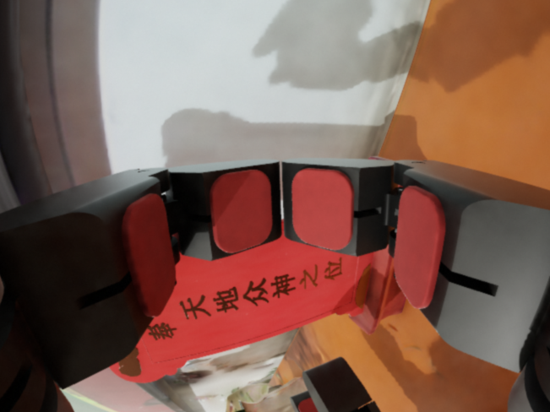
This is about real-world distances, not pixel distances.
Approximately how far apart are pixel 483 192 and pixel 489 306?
27 mm

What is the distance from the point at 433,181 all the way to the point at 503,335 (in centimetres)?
4.6

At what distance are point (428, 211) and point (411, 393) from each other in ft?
1.148

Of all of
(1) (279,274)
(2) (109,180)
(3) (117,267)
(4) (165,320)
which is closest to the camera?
(3) (117,267)

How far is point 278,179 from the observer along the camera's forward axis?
0.131 m

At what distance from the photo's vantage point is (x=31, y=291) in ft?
0.131

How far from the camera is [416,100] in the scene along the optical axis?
0.749 ft

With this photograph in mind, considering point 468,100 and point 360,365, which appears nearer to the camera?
point 468,100

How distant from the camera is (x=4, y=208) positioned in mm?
113

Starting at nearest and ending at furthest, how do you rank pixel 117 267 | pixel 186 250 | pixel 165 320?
pixel 117 267, pixel 186 250, pixel 165 320

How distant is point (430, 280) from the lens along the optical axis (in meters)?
0.062

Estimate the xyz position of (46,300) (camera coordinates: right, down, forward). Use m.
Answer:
(-0.050, 0.021, 0.043)

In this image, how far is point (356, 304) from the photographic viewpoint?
0.863 feet

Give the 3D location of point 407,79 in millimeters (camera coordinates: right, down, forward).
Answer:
(131, -126, 232)

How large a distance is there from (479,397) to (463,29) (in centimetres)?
35.6

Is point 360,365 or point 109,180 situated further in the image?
point 360,365

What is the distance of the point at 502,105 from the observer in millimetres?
150

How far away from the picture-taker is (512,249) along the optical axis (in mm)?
42

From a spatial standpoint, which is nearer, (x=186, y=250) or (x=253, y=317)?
(x=186, y=250)

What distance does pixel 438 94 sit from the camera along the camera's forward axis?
0.669ft

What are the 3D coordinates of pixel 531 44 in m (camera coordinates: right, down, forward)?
(0.184, -0.116, 0.110)

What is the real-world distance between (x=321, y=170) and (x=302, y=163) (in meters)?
0.012

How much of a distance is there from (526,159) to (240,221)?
205mm
